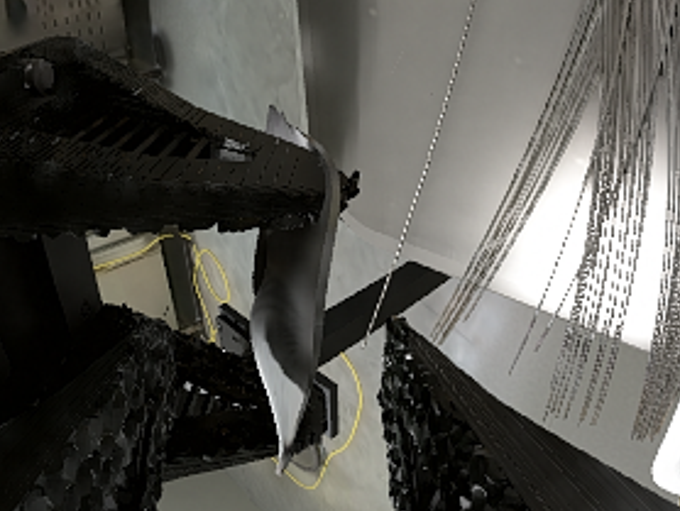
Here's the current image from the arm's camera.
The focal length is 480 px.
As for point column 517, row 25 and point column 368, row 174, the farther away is point column 368, row 174.
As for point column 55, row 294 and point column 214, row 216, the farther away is point column 55, row 294.
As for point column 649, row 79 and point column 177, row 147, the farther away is point column 649, row 79.
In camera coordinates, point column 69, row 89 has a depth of 3.4 in.
